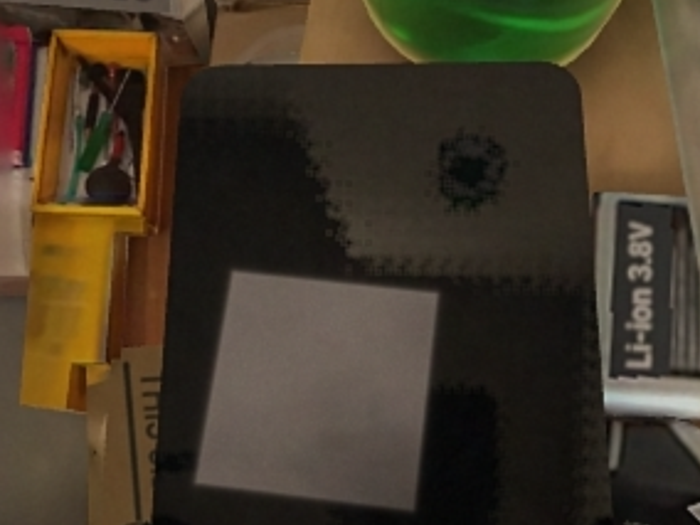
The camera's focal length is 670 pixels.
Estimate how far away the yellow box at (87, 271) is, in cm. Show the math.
Physical size ≈ 46.5 cm
Opposite edges: (73, 411), (113, 29)
Apparent size = √((113 − 73)² + (411 − 29)²) = 384 px
Depth = focal length × physical size / apparent size = 670 × 46.5 / 384 = 81.1 cm
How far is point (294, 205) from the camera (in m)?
0.116
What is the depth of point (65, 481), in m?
0.855
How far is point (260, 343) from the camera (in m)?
0.111
